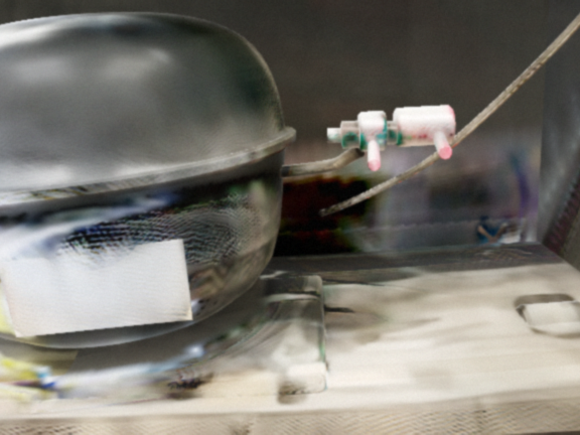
the spot at <146, 195> depth from viewpoint (millimetres): 218
depth at the spot at <53, 29> (millimetres): 220
camera range to the dark grey rounded machine near <122, 148> (millimetres): 212
